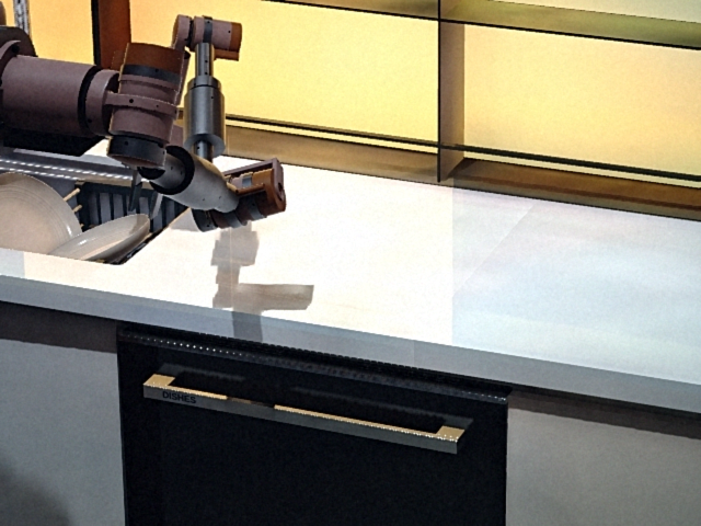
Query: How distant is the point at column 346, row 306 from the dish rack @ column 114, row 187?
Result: roughly 0.68m
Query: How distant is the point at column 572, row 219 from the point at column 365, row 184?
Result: roughly 0.35m
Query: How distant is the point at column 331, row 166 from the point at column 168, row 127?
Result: roughly 0.97m
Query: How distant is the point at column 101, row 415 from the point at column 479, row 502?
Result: roughly 0.59m
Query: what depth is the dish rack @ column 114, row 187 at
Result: roughly 4.39m
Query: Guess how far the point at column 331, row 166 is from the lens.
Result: roughly 4.36m
